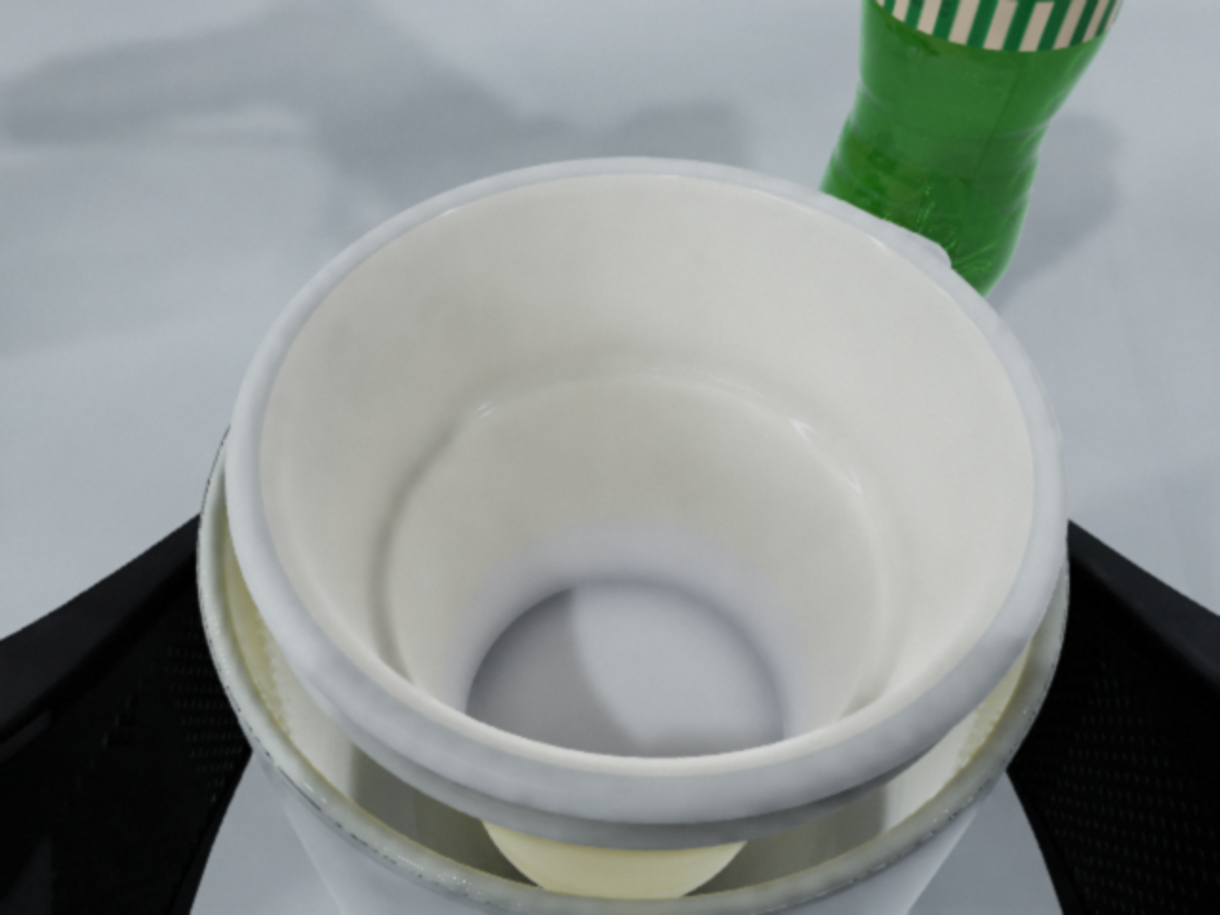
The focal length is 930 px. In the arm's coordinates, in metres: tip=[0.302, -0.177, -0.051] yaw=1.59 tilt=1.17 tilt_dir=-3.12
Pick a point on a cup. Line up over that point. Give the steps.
Cup: at (508, 548)
Where the gripper would land: (620, 644)
Gap right in the image ≈ -0.017 m
Gap up in the image ≈ 0.006 m
Image right, in the arm's axes = (cos(yaw), sin(yaw)) = (cos(1.59), sin(1.59)) = (-0.019, 1.000)
Image up, in the arm's axes = (-sin(yaw), cos(yaw)) = (-1.000, -0.019)
Move = gap right × image right + gap up × image up = -0.017 × (-0.019, 1.000) + 0.006 × (-1.000, -0.019) = (-0.006, -0.017) m
New position = tip + move = (0.302, -0.177) + (-0.006, -0.017) = (0.296, -0.194) m
Length of the move = √((-0.006)² + (-0.017)²) = 0.018 m
Lined up before the move (within 0.02 m)? 0.018 < 0.02, so yes
